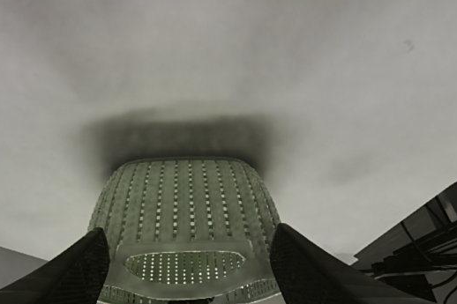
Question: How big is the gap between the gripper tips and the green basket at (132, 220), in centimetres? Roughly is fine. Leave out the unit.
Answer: 5

